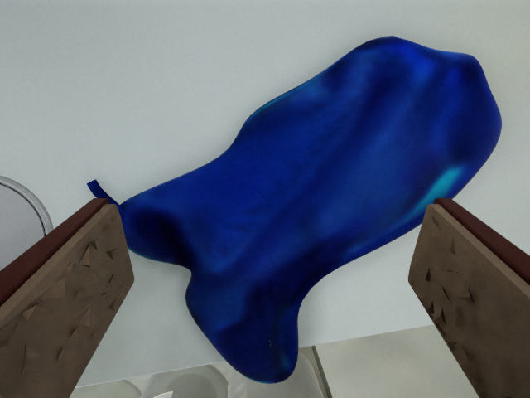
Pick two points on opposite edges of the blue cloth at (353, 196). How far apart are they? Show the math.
Physical size ≈ 16.5 cm
Edges: (190, 279), (501, 121)
Size in pixels = √((501 − 190)² + (279 − 121)²) = 349 px
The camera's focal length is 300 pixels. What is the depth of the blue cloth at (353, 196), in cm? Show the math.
Depth = focal length × physical size / size in pixels = 300 × 16.5 / 349 = 14.2 cm
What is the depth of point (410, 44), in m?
0.143
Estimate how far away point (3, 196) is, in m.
0.153
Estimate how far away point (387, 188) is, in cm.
13.7
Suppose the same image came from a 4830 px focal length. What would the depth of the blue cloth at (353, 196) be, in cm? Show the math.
Depth = focal length × physical size / size in pixels = 4830 × 16.5 / 349 = 228.4 cm
